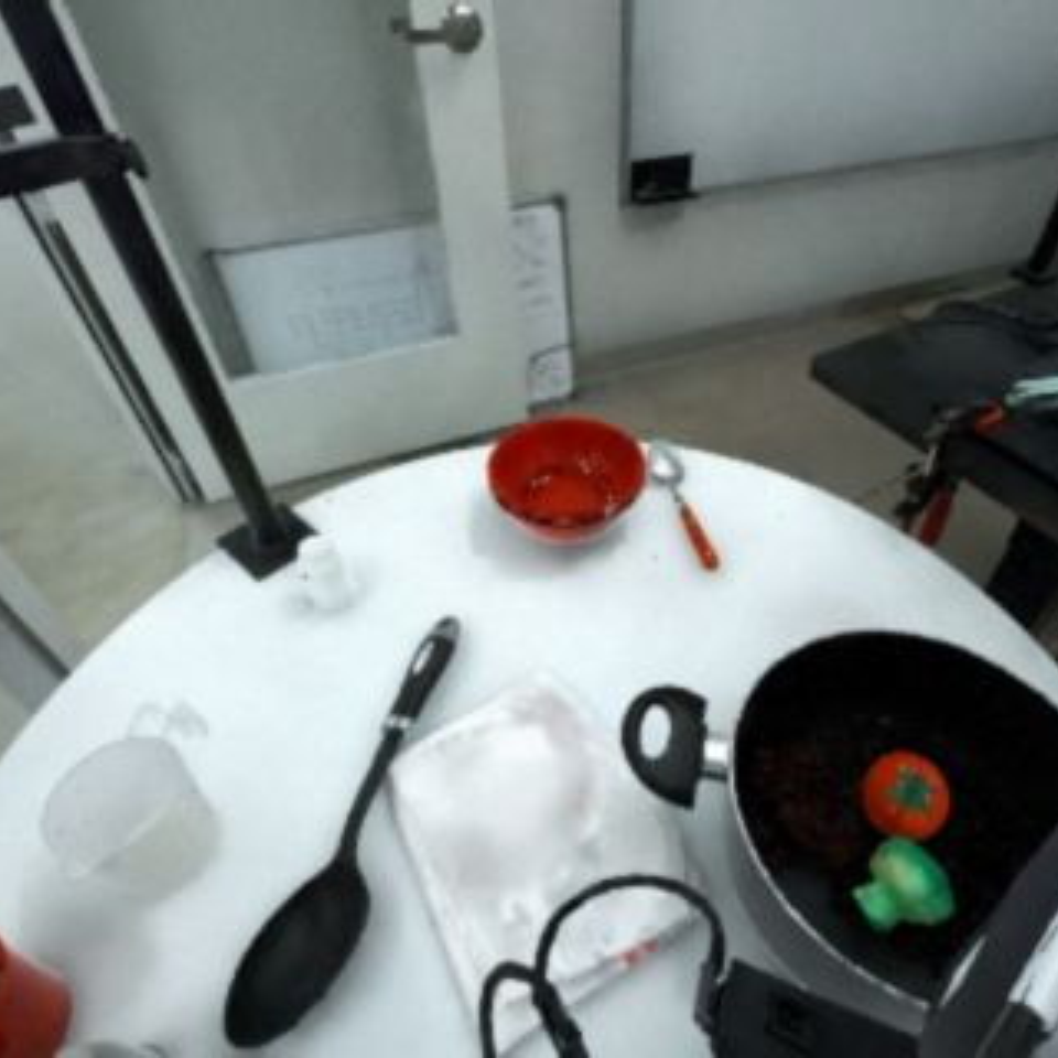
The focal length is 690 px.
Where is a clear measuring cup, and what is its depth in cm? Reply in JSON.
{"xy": [166, 824], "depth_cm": 44.2}
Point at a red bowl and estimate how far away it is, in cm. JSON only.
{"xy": [560, 451], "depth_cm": 78.3}
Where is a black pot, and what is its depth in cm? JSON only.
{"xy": [798, 900], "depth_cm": 47.8}
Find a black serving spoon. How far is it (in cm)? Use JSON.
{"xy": [285, 950], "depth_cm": 45.1}
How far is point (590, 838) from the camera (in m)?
0.504
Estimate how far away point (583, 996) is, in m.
0.435
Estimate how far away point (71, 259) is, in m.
1.426
